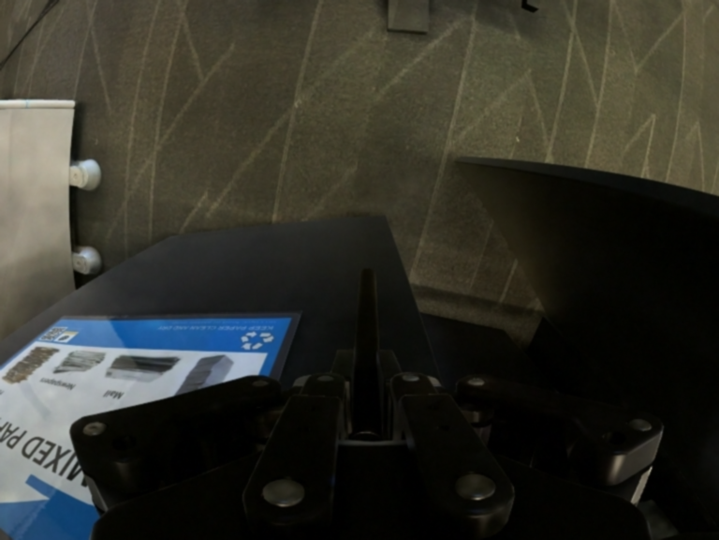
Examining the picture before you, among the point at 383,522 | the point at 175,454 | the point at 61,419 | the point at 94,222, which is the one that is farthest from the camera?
the point at 94,222

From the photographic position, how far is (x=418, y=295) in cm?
73.1

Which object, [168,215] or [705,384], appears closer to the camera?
[705,384]

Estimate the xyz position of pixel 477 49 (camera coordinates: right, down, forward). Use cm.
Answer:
(23.8, -44.4, 53.9)

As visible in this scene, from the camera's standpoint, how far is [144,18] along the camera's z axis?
0.497 m

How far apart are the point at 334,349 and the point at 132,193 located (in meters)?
0.720

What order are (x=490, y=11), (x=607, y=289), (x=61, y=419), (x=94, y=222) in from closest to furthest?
(x=61, y=419)
(x=607, y=289)
(x=490, y=11)
(x=94, y=222)

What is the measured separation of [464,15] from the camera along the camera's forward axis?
1.683 feet

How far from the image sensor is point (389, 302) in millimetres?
270

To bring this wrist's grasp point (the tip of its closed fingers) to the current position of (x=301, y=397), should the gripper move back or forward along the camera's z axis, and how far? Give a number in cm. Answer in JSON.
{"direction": "back", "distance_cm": 6.9}

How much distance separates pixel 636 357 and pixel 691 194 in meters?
0.275

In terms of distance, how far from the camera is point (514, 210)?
18.09 inches

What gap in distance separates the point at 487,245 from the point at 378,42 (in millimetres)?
478

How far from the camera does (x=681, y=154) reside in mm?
578

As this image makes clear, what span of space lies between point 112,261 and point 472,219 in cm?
89.1

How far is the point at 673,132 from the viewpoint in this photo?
1.835 ft

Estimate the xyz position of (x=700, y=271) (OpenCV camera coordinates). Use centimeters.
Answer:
(20.7, 0.1, 12.6)

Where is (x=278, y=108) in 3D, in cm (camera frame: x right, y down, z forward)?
(-16.0, -31.9, 59.2)

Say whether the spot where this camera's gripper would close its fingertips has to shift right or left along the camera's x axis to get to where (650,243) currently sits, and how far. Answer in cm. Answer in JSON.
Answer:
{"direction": "right", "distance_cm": 20.3}

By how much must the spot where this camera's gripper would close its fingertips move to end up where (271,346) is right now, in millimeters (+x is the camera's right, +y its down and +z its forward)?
(-61, 6, 73)

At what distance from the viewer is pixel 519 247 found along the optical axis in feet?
1.922

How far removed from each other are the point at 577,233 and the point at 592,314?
0.173 m

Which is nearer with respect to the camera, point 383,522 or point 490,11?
point 383,522

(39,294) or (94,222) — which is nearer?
(39,294)

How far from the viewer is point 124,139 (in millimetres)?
602

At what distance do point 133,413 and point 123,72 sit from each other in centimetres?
85.4

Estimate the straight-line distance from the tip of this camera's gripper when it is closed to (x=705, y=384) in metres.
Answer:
0.291
